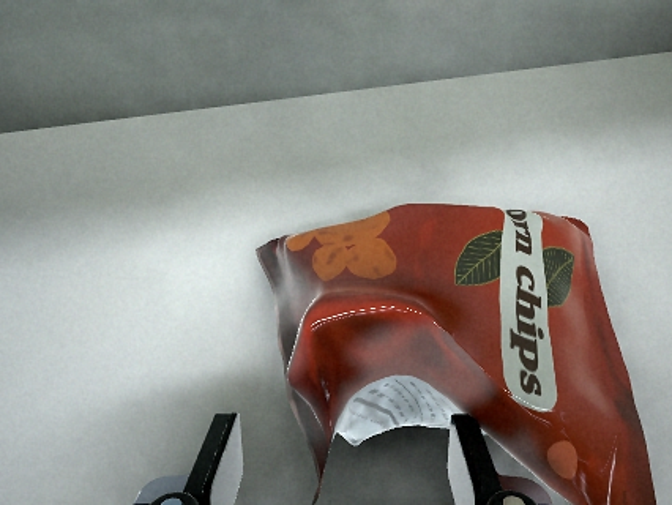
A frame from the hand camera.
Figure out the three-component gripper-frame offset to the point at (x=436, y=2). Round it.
right 4 centimetres, then up 14 centimetres, then forward 16 centimetres
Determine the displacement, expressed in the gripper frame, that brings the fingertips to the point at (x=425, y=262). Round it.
right 3 centimetres, then up 4 centimetres, then forward 4 centimetres
